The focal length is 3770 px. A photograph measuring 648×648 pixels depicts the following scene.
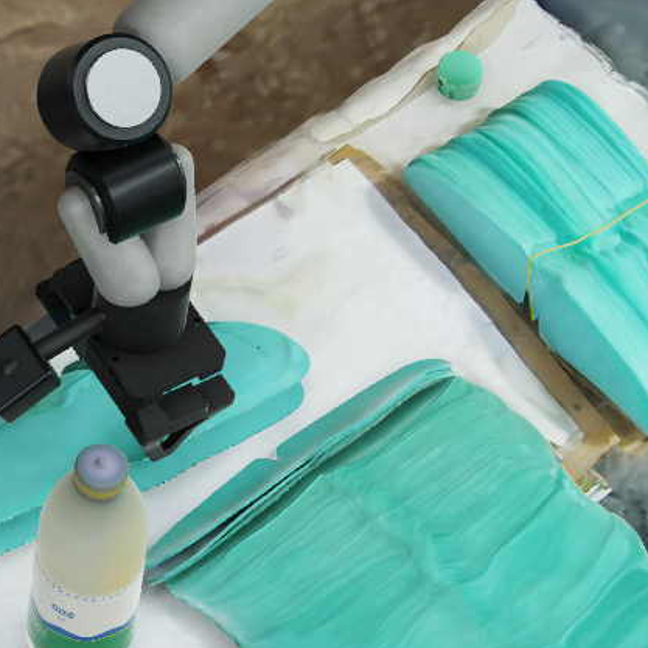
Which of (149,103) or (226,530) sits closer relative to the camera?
(149,103)

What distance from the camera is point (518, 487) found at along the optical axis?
2.331m

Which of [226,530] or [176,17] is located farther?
[226,530]

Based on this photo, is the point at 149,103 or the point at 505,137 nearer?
the point at 149,103

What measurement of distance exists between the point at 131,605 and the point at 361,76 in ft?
4.605

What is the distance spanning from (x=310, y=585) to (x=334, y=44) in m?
1.335

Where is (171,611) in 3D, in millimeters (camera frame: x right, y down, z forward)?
(-93, 176, 2309)

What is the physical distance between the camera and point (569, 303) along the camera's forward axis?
241.2 cm

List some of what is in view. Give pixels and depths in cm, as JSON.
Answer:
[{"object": "translucent bottle", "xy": [92, 605], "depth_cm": 217.0}]

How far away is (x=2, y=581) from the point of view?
2305 mm

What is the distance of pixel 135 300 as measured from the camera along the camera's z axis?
2.185m

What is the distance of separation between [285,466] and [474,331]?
0.584 feet

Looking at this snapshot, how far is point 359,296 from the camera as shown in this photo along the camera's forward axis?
96.60 inches

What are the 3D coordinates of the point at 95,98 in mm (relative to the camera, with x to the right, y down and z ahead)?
(-128, -126, 2109)

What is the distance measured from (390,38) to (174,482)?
1269 millimetres

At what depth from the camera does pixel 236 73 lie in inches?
138.59

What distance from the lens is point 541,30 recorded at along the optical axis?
2.607 metres

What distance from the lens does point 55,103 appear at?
212.9 cm
